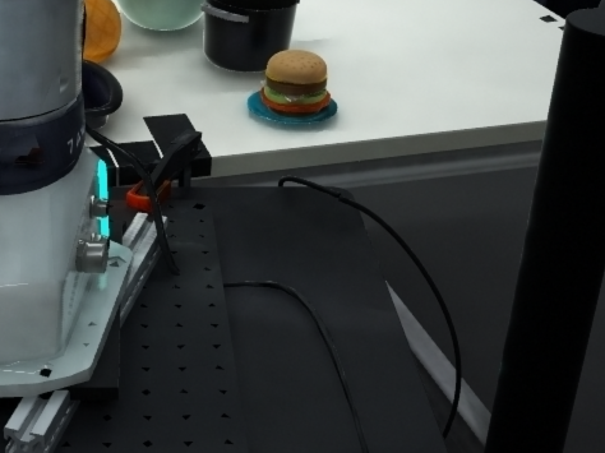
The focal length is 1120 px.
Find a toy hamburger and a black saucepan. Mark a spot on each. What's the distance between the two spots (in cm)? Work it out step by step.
Toy hamburger: at (303, 77), depth ≈ 122.0 cm
Black saucepan: at (243, 18), depth ≈ 131.9 cm
Difference in the image plane ≈ 9.7 cm
Depth difference = 131.9 - 122.0 = 9.9 cm
Straight-line distance = sqrt(difference in the image plane^2 + depth difference^2) = sqrt(9.7^2 + 9.9^2) = 13.9 cm
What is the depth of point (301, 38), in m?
1.479
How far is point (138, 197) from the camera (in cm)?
95.5
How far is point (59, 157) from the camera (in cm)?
73.3
